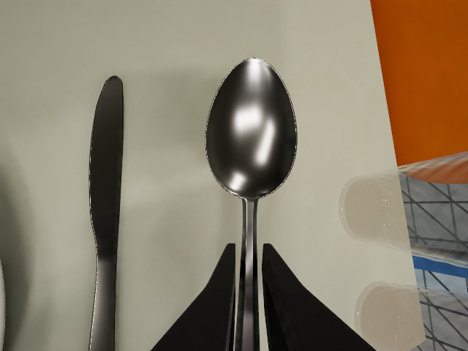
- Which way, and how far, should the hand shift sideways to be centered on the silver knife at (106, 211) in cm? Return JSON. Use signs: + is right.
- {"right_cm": -8}
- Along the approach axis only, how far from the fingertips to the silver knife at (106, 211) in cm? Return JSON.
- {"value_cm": 4}
